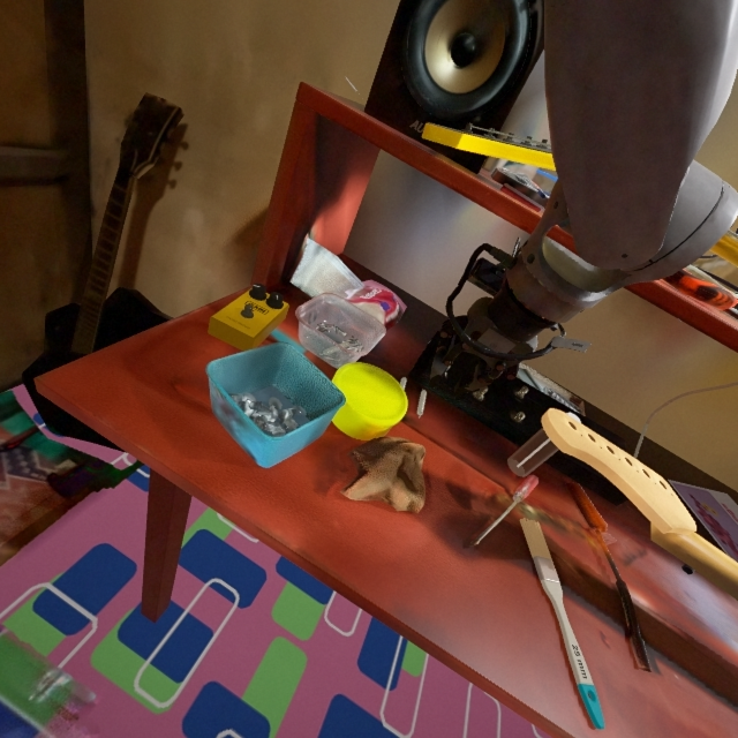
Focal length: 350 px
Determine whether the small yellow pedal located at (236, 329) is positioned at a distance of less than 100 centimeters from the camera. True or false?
True
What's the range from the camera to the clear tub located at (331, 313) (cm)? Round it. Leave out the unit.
56
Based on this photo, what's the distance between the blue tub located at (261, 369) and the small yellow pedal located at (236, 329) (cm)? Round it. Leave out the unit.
7
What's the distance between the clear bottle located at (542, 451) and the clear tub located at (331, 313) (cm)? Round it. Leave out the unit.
36
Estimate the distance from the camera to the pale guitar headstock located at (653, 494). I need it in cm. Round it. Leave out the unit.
33
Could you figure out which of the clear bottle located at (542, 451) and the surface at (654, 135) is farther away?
clear bottle located at (542, 451)
